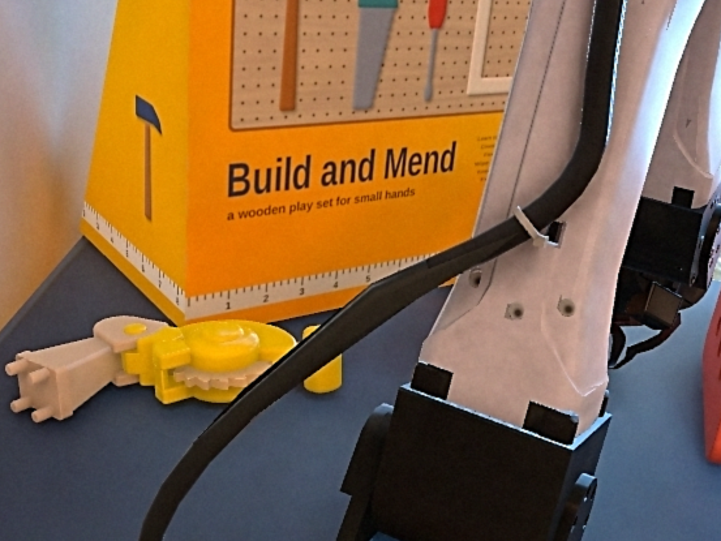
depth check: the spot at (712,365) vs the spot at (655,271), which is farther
Comparing how far the spot at (712,365) and the spot at (655,271) are from the camera, the farther is the spot at (712,365).
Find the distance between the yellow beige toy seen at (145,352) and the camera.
Seen from the camera, the yellow beige toy seen at (145,352) lies at a depth of 60.2 cm.
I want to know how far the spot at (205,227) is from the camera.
From the viewpoint of this photo, the spot at (205,227) is 65.1 cm away.
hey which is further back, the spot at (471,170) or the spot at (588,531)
As for the spot at (471,170) and the spot at (588,531), the farther away is the spot at (471,170).
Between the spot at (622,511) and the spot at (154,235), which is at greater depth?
Between the spot at (622,511) and the spot at (154,235), the more distant from the lens is the spot at (154,235).
